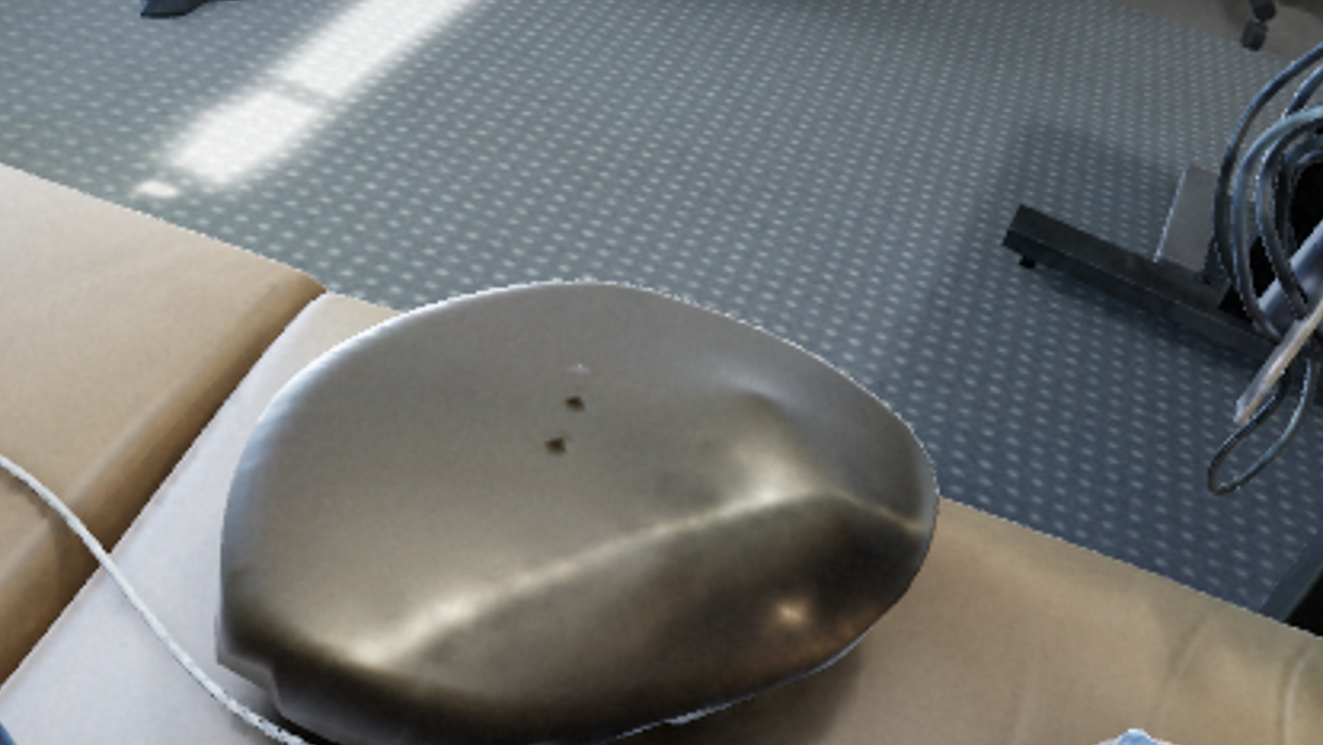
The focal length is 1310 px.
Range to the dark glossy oval shell at (448,548)? Round it.
=> 44 cm
What is the width of the dark glossy oval shell at (448,548)? Round it.
=> 27 cm
